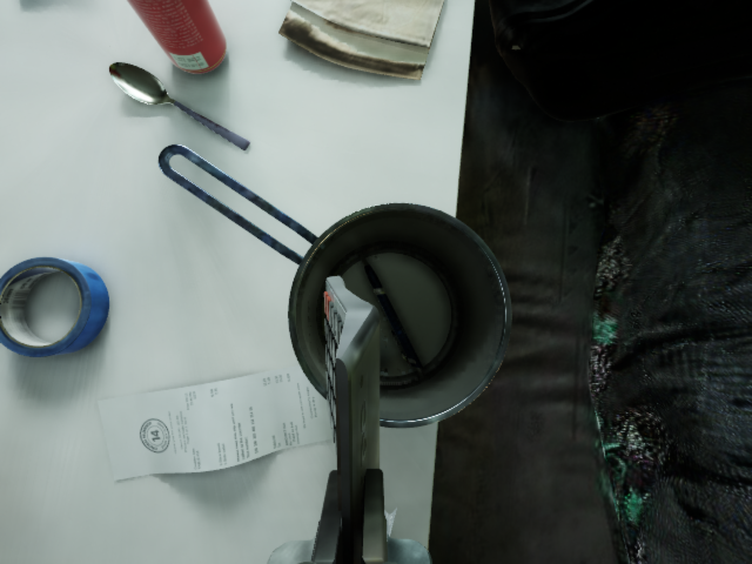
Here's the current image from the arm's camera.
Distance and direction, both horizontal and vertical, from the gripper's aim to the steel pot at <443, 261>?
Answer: Right: 78 millimetres, up: 60 millimetres
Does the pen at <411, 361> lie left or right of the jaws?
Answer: Right
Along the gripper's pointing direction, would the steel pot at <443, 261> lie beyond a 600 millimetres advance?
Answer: No
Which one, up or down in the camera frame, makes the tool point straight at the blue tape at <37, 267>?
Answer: Up
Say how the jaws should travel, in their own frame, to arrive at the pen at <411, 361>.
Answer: Right: 44 millimetres, down: 38 millimetres, forward: 220 millimetres
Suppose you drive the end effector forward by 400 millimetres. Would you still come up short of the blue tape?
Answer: No
